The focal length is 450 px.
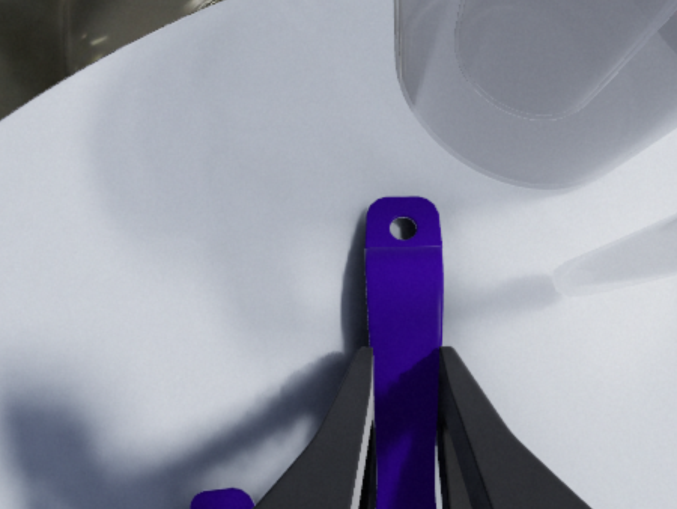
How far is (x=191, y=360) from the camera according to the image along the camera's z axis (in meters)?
0.112

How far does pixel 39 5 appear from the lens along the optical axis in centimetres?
35.0

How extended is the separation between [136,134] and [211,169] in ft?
0.097

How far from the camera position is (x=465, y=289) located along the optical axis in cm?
11.0

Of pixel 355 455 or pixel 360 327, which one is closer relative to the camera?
pixel 355 455

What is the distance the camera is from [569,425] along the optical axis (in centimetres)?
10.1

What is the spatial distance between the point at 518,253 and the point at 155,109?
11.3cm

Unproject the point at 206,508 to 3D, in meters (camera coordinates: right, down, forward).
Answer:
(-0.035, 0.065, 0.100)

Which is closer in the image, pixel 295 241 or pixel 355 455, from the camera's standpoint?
pixel 355 455

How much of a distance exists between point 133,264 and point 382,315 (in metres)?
0.070

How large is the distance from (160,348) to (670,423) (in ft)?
0.465

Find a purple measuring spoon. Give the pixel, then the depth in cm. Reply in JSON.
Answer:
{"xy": [411, 344], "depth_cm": 9.8}

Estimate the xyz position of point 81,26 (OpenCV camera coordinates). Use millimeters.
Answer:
(-291, -239, 400)

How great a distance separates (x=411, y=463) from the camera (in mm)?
98

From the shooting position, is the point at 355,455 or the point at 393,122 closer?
the point at 355,455

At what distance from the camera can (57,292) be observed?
0.387ft

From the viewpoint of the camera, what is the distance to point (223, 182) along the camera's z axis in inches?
4.74

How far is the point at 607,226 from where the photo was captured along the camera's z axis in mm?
110
